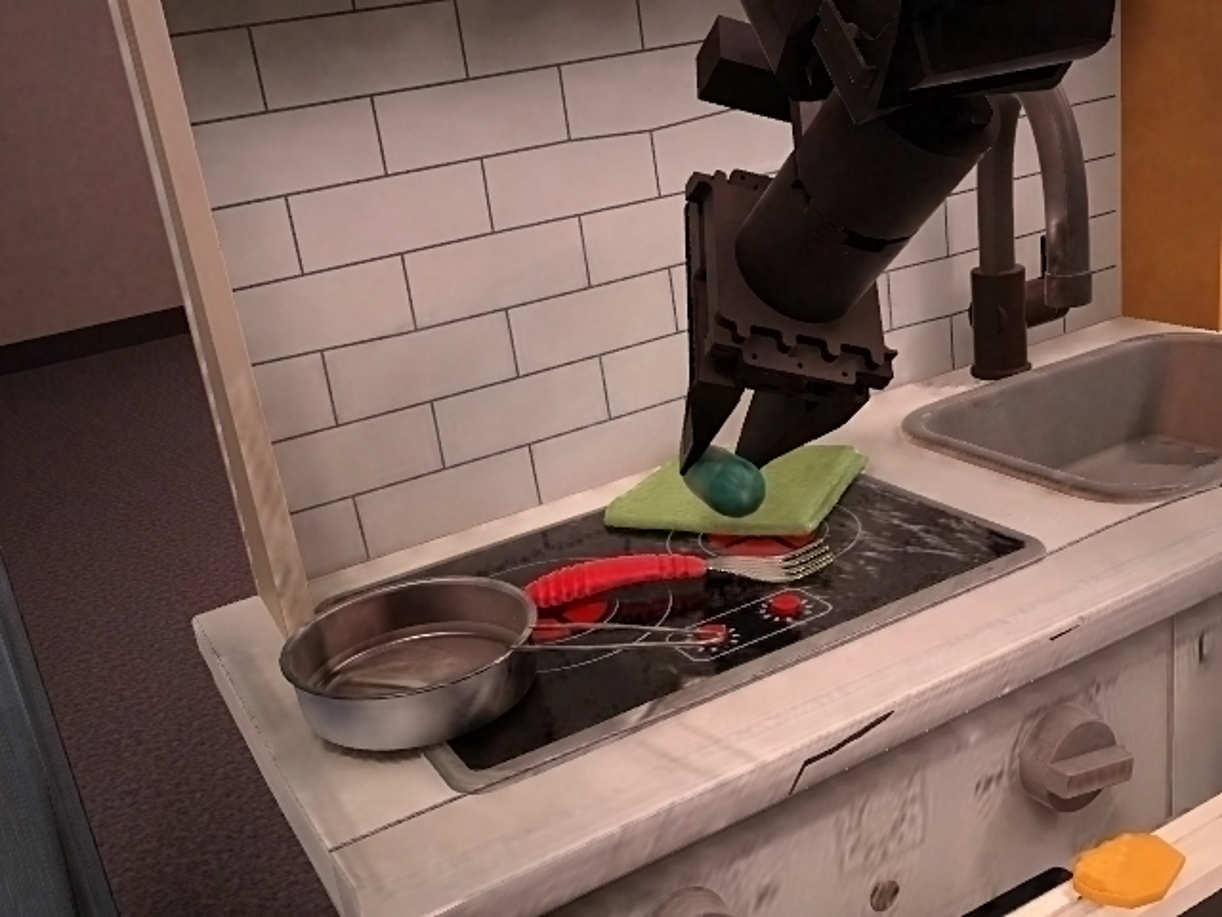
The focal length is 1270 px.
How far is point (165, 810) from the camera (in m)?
1.63
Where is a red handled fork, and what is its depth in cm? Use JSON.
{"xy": [755, 570], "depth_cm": 55.4}
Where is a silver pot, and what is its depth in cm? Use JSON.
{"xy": [464, 625], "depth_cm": 53.8}
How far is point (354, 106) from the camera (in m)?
0.59
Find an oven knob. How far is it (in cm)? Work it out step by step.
Pixel: (1074, 749)
Opposite edges: (1029, 794), (1110, 727)
Apparent size = sqrt((1110 - 1029)^2 + (794 - 727)^2) = 105 px
True size: about 4.2 cm
Depth = focal length * true size / apparent size = 1270 * 4.2 / 105 = 50.8 cm
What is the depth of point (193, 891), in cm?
146.5
